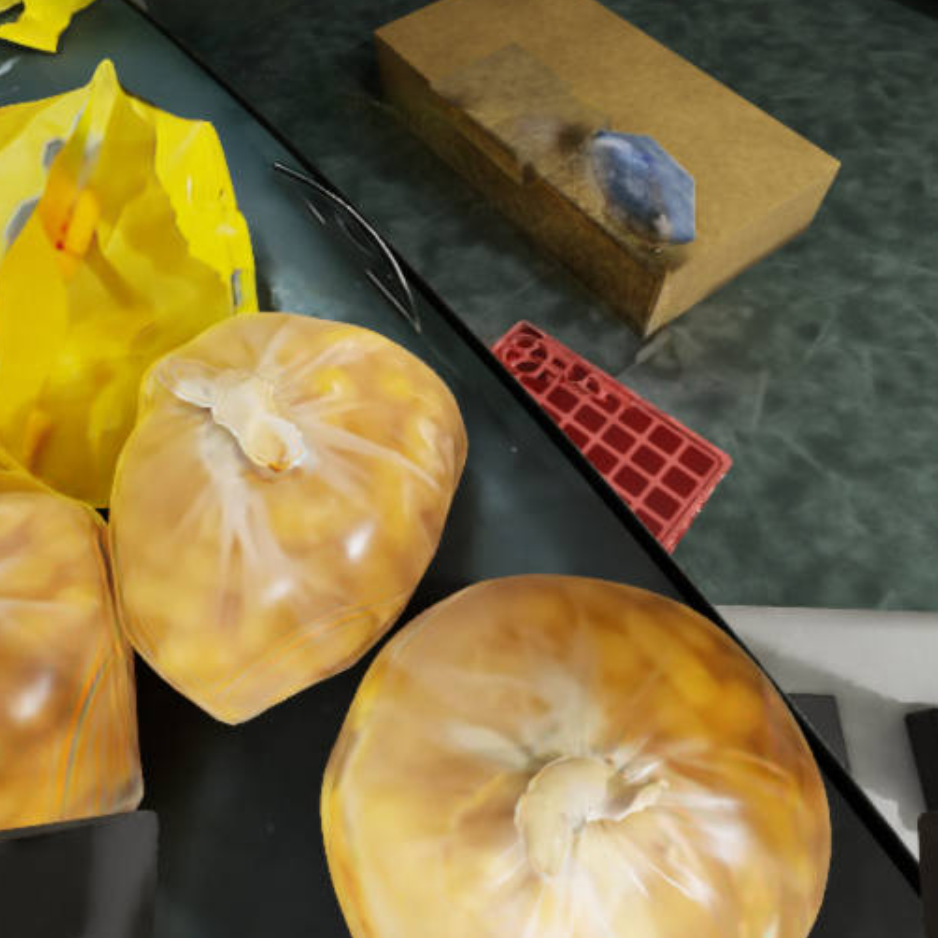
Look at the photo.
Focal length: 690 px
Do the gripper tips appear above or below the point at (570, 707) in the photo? Below
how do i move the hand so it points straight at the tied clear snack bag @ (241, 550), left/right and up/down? 0.078 meters left / 0.021 meters up
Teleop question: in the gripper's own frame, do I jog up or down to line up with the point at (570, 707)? Down
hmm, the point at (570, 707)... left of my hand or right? Right
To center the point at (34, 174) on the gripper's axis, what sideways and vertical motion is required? 0.187 meters left / 0.171 meters up
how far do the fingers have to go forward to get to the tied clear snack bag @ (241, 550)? 0.140 meters
